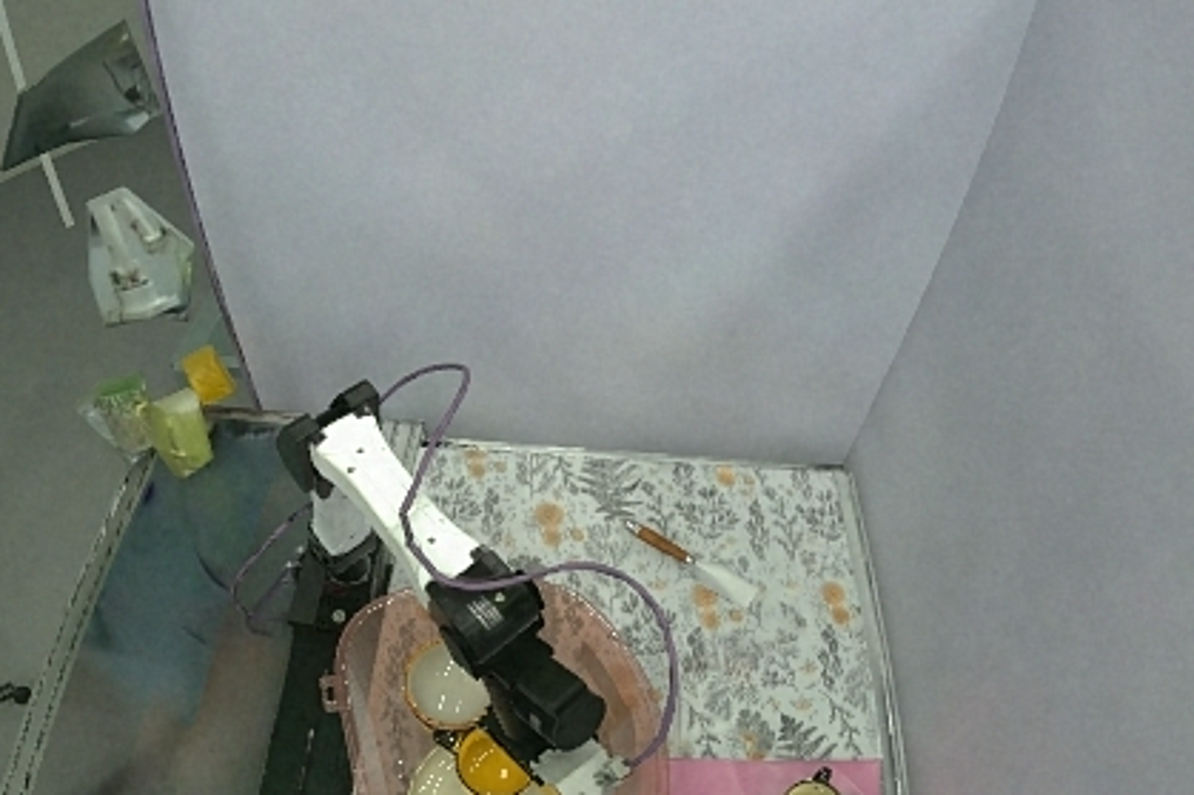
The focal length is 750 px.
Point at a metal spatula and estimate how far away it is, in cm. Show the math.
Position in the image: (736, 588)
Edges: (624, 523), (752, 599)
Size in the image = √((752 − 624)² + (599 − 523)²) = 149 px
Real size ≈ 22.5 cm
Depth = focal length × real size ÷ size in the image = 750 × 22.5 ÷ 149 = 113.3 cm
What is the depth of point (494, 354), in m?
1.14
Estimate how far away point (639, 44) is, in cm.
77.0
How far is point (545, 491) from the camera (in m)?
1.17
